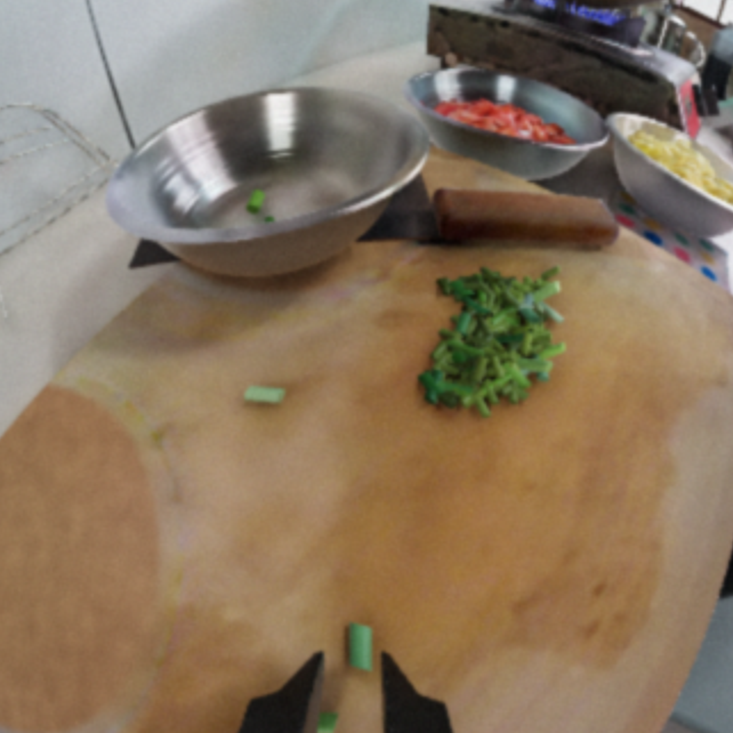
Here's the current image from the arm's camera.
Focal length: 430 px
Which way is the steel bowl at [334, 172] from the hand, and how far along each of the hand's axes?
17 millimetres left, 219 millimetres up and 136 millimetres forward to reach the steel bowl at [334, 172].

I need to point straight at the cleaver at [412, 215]. How much left/right, how much up/down?
The offset is 30 millimetres right and 181 millimetres up.

Lateral offset, tool tip to pixel [642, 558]?
112 millimetres right, roughly.

how far in front of the tool tip is the cleaver, along the approach
Approximately 121 millimetres.

How far is pixel [284, 149] laterally from where the fingertips are?
Roughly 50 millimetres left for pixel [284, 149].

to get to pixel [508, 562], which way does the gripper go and how far on each axis
Move 54 millimetres right, 18 millimetres up and 28 millimetres forward.

how far ahead along the gripper direction is pixel [284, 149]
Pixel [284, 149]: 138 millimetres.

